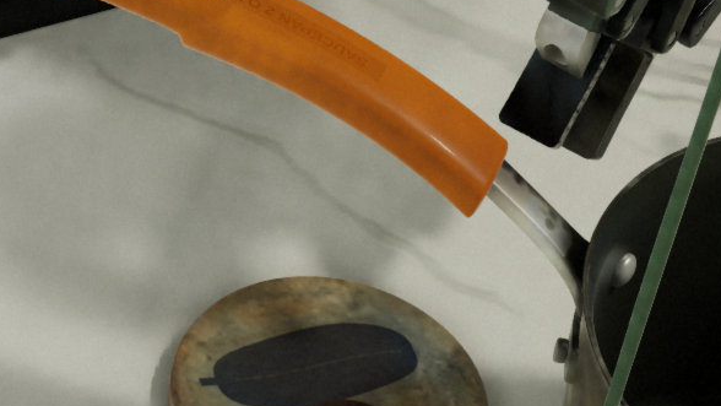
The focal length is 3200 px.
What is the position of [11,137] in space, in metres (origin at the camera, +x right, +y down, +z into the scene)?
(-0.115, -0.021, 1.053)

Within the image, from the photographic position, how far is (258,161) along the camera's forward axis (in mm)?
1067

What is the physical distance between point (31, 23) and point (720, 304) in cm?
26.2

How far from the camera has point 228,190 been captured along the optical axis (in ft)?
3.46

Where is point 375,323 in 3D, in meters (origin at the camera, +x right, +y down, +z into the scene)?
(0.005, 0.038, 1.013)

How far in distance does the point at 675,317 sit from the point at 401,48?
17.9 centimetres

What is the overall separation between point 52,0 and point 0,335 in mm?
151

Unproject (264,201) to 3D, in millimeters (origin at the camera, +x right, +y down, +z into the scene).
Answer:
(-32, 0, 1054)

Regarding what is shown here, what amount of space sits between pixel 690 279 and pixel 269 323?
0.437 feet

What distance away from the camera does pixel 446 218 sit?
1.06 m

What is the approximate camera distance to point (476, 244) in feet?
3.47

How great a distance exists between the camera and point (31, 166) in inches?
41.17

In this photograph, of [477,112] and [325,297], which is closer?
[325,297]

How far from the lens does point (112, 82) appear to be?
1081 millimetres

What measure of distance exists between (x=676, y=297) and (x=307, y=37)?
160 millimetres

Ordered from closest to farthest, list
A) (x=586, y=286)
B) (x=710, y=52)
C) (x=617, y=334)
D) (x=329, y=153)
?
(x=586, y=286) < (x=617, y=334) < (x=329, y=153) < (x=710, y=52)

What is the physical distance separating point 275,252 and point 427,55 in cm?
11.8

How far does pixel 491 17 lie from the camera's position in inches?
44.96

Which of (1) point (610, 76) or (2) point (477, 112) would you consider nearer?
(1) point (610, 76)

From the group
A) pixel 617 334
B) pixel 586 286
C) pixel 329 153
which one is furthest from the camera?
pixel 329 153

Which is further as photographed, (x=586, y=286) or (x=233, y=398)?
(x=233, y=398)

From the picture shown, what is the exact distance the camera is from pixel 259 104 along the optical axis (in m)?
1.09

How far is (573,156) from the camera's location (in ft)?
3.60
